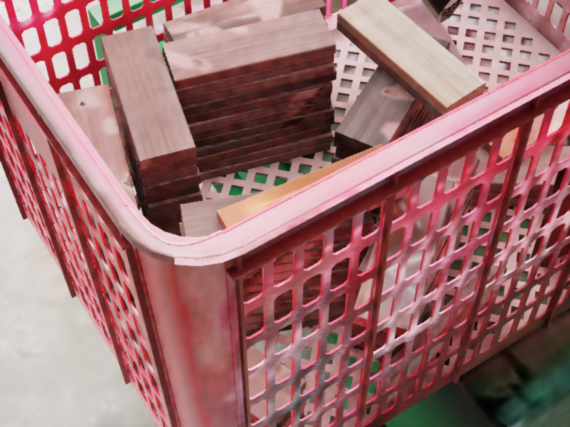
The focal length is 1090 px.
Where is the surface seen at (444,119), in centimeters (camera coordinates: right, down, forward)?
(8.7, -5.1, 59.3)

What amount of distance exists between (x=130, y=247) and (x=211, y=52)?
15.39 inches

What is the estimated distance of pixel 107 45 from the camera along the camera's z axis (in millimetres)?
959

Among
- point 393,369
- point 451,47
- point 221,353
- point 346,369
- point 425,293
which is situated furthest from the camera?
point 451,47

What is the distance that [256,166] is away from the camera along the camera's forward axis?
106.6 centimetres

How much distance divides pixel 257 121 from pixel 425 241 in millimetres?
352

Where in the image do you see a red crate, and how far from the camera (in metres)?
[200,354], 0.642 metres

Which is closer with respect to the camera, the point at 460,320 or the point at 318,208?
the point at 318,208

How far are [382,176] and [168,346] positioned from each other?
0.18 metres

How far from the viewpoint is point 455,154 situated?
2.041 ft

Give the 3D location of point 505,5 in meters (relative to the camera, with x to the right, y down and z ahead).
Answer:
(0.242, -0.228, 1.198)

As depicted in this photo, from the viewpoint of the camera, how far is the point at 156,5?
1.00 metres

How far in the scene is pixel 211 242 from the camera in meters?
0.55

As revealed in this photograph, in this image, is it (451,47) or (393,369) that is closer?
(393,369)

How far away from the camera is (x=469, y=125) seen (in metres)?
0.59

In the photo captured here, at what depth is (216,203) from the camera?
86.0cm

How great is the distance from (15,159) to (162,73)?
146 millimetres

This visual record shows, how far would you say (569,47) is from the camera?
114.1cm
